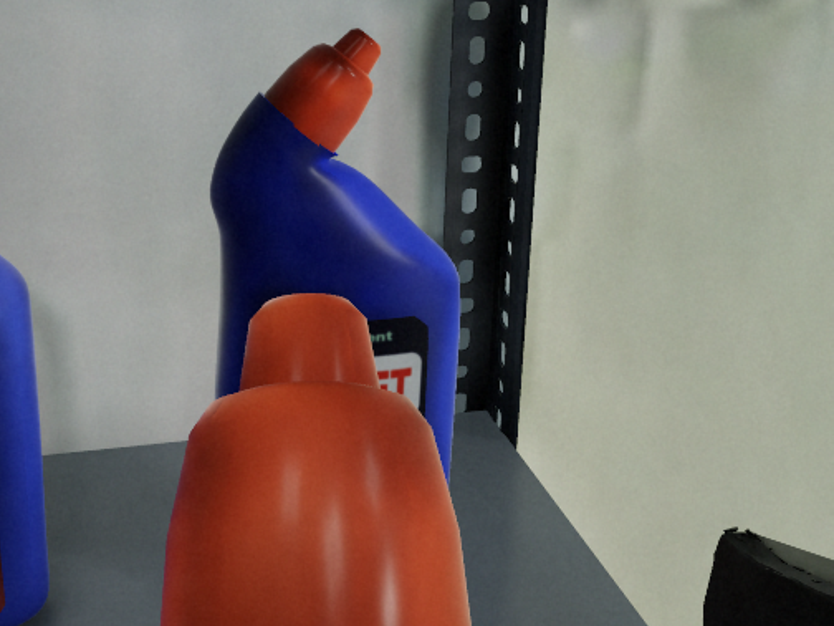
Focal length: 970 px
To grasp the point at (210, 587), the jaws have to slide left.
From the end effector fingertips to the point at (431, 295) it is 269 millimetres.
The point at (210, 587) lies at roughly 90 millimetres from the camera.
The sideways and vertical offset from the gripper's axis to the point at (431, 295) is 42 millimetres right and 75 millimetres down.
